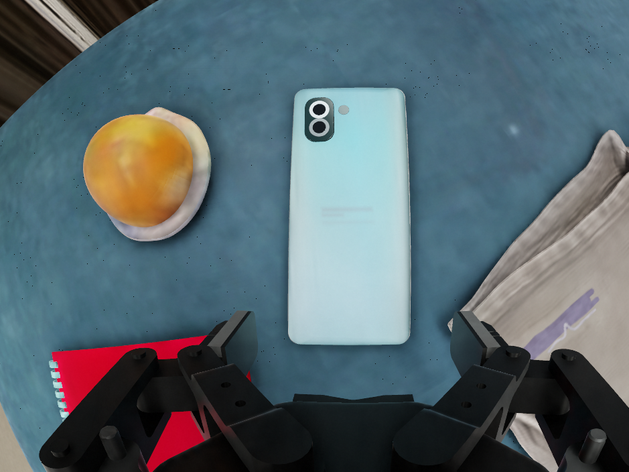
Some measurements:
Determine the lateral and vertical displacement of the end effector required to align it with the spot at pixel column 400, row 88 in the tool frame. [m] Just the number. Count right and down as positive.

(0.03, -0.13)

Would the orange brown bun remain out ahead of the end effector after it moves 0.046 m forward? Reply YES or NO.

NO

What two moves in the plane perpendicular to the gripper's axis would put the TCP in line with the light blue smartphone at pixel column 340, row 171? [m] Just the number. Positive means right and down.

(-0.01, -0.07)

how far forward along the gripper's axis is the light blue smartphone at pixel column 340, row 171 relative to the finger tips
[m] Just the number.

0.07

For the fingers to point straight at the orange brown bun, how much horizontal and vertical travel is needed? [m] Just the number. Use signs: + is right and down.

(-0.12, -0.07)

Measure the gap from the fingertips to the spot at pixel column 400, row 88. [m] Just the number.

0.16

